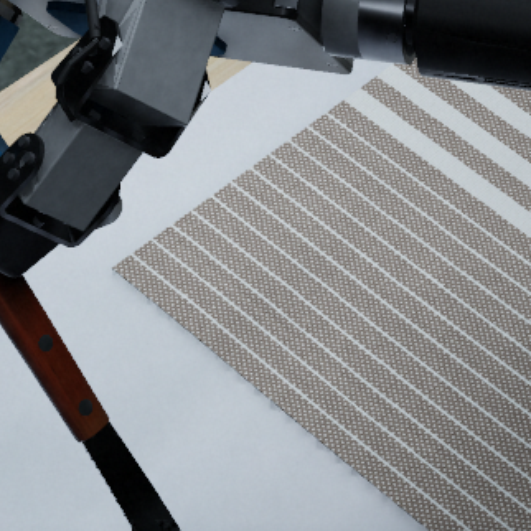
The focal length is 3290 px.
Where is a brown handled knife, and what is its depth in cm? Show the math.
Position in the image: (53, 378)
Edge pixels: (33, 375), (69, 352)
Size in the image = sqrt((69 - 33)^2 + (375 - 352)^2) = 43 px
Physical size: about 1.5 cm
Depth = focal length * physical size / size in the image = 3290 * 1.5 / 43 = 114.8 cm
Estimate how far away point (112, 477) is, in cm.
113.5
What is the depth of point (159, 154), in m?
1.076
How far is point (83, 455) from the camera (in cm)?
142.8
